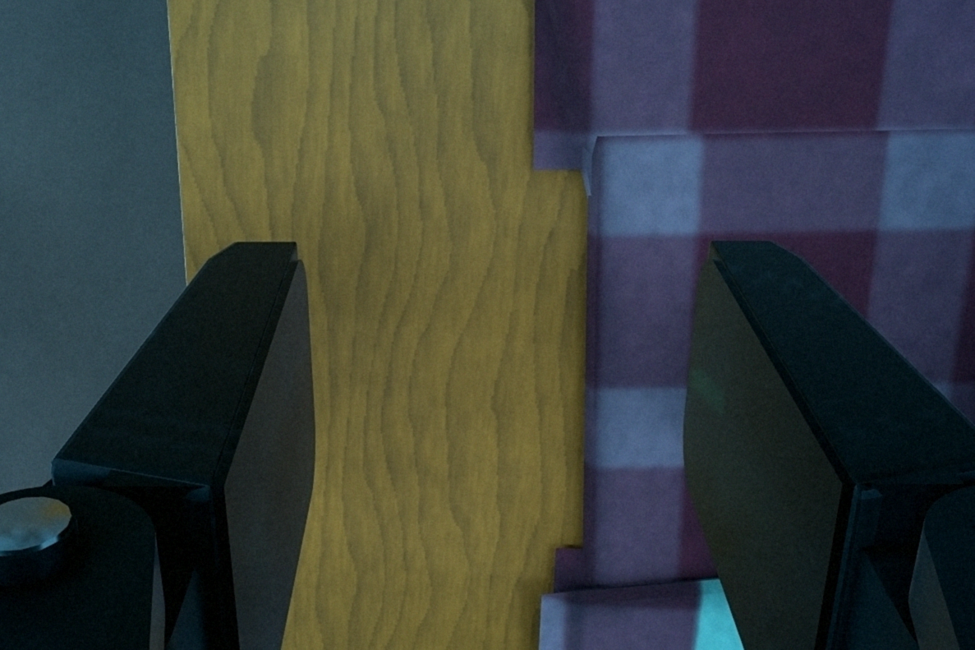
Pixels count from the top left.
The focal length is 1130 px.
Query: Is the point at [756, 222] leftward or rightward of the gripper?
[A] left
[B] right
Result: [B]
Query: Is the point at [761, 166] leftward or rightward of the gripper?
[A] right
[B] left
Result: [A]
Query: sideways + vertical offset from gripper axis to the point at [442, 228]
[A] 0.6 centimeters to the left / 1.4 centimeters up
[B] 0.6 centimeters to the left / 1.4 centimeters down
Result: [B]
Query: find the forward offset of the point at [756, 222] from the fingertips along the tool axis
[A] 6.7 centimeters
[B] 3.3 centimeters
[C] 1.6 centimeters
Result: [A]
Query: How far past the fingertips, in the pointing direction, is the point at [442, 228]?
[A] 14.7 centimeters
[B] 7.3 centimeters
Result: [B]
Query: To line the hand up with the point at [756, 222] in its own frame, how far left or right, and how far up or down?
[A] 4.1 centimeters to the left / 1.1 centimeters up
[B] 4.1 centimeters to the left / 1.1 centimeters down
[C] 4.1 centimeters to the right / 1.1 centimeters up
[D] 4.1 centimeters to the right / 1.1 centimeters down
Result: [D]
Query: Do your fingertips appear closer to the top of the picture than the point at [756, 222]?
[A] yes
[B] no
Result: [B]
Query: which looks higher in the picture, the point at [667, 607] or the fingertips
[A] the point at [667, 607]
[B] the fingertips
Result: [B]
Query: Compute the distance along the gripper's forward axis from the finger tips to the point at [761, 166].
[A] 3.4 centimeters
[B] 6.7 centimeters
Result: [B]
